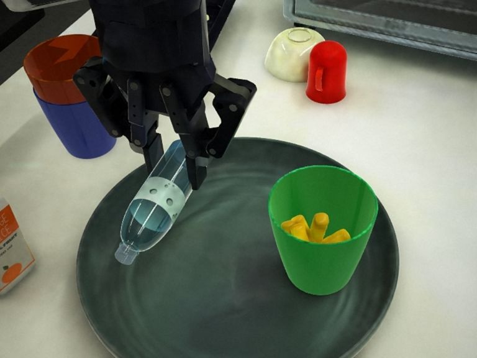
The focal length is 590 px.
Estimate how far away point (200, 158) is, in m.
0.449
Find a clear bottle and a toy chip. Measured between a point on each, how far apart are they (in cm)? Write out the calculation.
Clear bottle: pixel (140, 224), depth ≈ 42.9 cm
Toy chip: pixel (315, 227), depth ≈ 44.1 cm
Offset across the image ≈ 12.9 cm
Depth offset = 44.1 - 42.9 = 1.2 cm
Distance = √(offset across the image² + depth offset²) = √(12.9² + 1.2²) = 13.0 cm
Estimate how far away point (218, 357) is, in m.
0.425
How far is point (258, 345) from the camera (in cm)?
43.1
